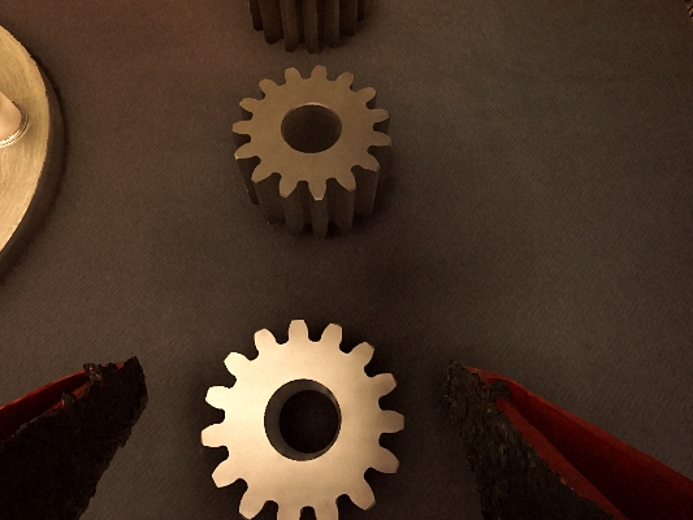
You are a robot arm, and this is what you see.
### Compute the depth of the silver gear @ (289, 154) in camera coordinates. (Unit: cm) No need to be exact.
11 centimetres

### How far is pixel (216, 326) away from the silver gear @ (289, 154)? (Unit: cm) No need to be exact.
5 centimetres

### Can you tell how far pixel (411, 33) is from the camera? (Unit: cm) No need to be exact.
16 centimetres

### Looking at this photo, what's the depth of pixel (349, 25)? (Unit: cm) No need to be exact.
16 centimetres

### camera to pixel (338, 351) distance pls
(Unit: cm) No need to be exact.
10 centimetres

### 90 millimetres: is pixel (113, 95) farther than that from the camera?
Yes

